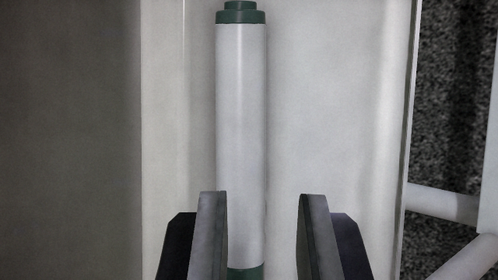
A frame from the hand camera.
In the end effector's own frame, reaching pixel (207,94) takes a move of 1 inch to the left, 0 inches up and 3 inches forward.
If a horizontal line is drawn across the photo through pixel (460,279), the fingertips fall above it.
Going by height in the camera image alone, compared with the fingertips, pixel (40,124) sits higher.
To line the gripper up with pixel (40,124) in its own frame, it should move 7 inches to the left and 5 inches down.
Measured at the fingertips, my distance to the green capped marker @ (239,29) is 3 inches.
